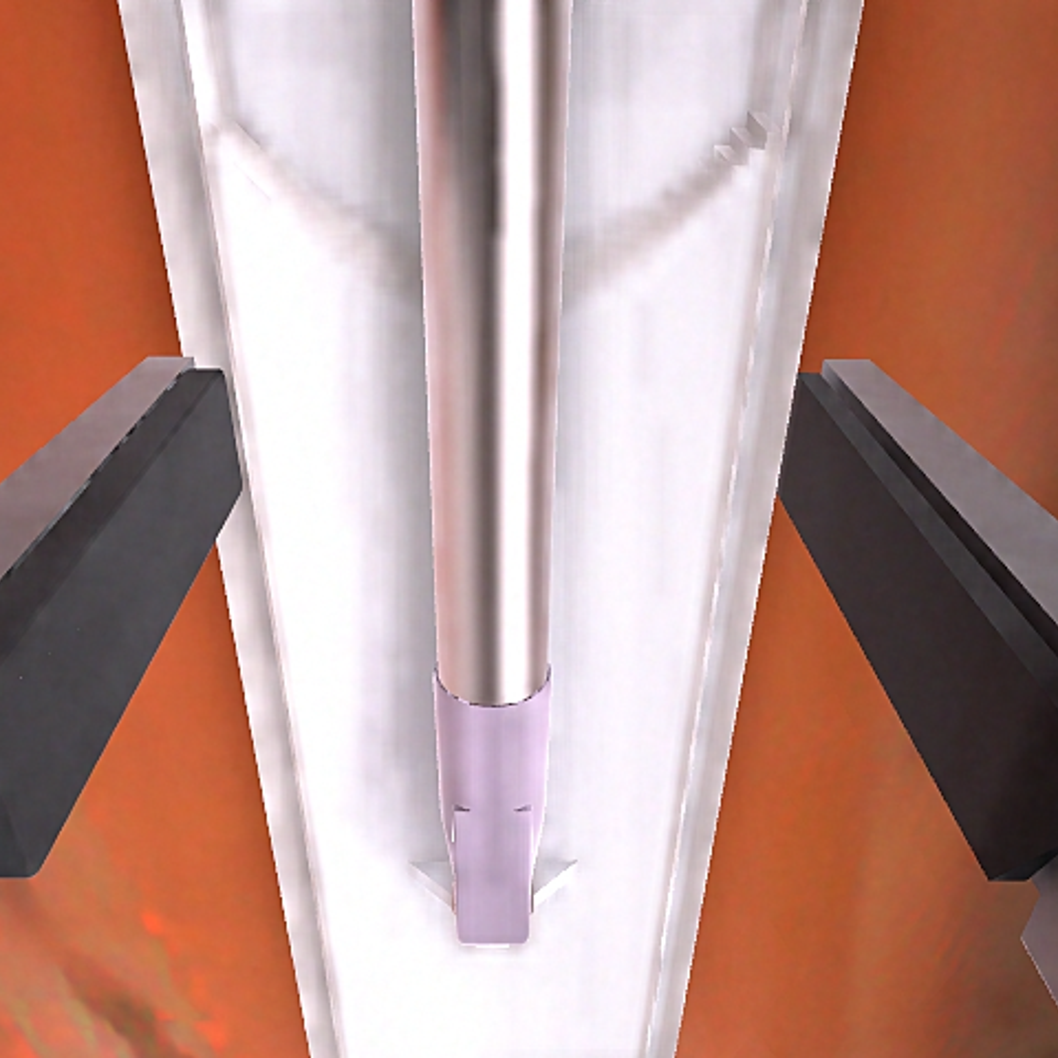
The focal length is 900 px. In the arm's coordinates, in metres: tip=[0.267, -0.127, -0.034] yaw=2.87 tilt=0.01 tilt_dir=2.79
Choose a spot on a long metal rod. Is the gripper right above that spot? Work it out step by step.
Long metal rod: pixel (497, 292)
Spot straight below the gripper: (504, 272)
Offset right in the picture ≈ -0.001 m
Offset up in the picture ≈ -0.003 m
Picture right, in the arm's axes = (cos(yaw), sin(yaw)) = (cos(2.87), sin(2.87)) = (-0.963, 0.268)
Picture up, in the arm's axes = (-sin(yaw), cos(yaw)) = (-0.268, -0.963)
Move = offset right × picture right + offset up × picture up = -0.001 × (-0.963, 0.268) + (-0.003) × (-0.268, -0.963) = (0.002, 0.003) m
Target = tip + move = (0.267, -0.127) + (0.002, 0.003) = (0.269, -0.124) m
Length of the move = √(0.002² + 0.003²) = 0.004 m
Lined up (within 0.02 m)? 0.004 < 0.02, so yes
